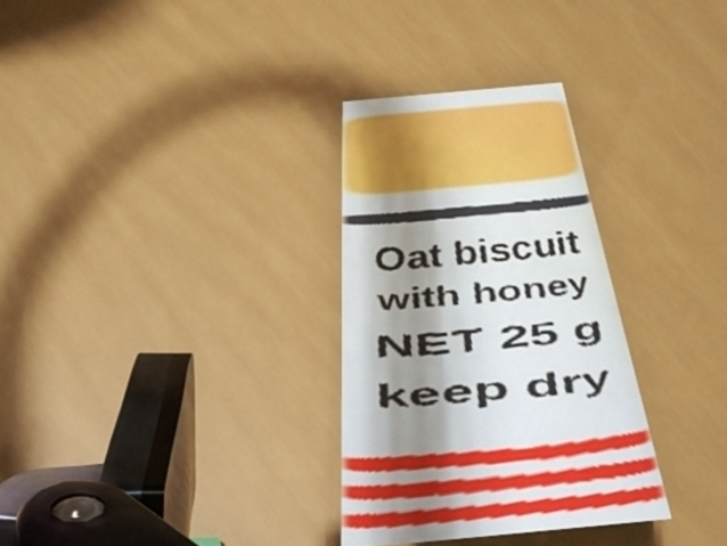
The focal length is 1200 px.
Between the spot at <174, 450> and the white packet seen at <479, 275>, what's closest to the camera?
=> spot at <174, 450>
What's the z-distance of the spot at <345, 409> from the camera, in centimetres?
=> 20.1
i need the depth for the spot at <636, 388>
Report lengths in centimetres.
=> 20.5
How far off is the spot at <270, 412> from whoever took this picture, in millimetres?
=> 266
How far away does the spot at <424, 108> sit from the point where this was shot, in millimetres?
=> 254
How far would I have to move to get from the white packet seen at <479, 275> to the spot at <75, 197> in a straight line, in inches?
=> 4.4
